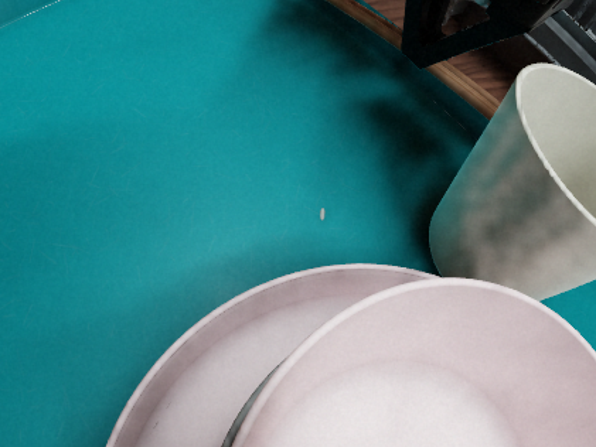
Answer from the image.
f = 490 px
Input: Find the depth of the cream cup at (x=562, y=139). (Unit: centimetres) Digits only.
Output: 18.1
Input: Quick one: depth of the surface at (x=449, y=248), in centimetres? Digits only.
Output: 18.2
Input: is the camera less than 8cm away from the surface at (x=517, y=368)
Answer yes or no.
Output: no
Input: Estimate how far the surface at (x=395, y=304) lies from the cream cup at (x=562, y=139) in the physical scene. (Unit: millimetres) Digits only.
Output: 127
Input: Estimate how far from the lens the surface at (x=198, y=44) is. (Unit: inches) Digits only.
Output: 9.2
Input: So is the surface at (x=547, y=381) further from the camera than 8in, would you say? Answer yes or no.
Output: no
